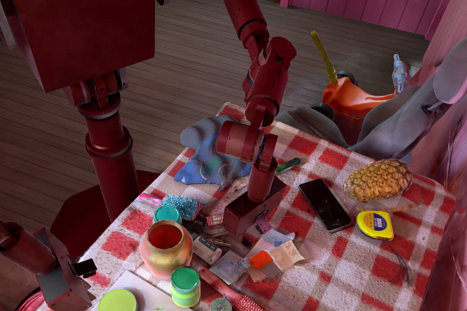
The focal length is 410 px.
<question>The small yellow pineapple, length end to end in meters?</question>
<answer>0.19m</answer>
<question>will need to grip the small yellow pineapple, how wide is it
Give it in meters.</question>
<answer>0.10m</answer>
<question>Which is closest to the camera between the small yellow pineapple and the orange ride-on toy?</question>
<answer>The small yellow pineapple</answer>
